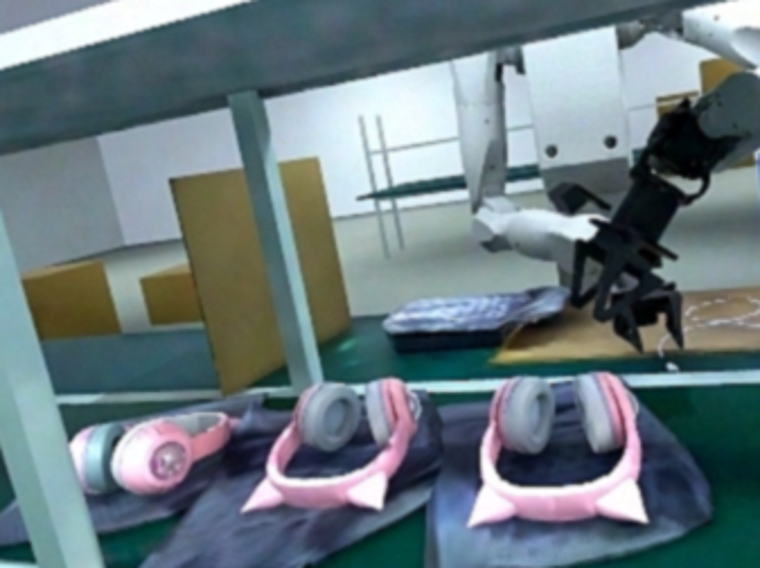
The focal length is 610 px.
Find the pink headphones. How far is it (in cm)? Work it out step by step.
Position in the image: (104, 465)
Opposite edges: (153, 419), (162, 492)
Size in pixels = √((162 - 153)² + (492 - 419)²) = 74 px
Physical size ≈ 9.1 cm
Depth = focal length · physical size / size in pixels = 610 · 9.1 / 74 = 75.0 cm
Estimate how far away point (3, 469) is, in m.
0.949
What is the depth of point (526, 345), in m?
1.097
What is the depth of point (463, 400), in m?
0.922
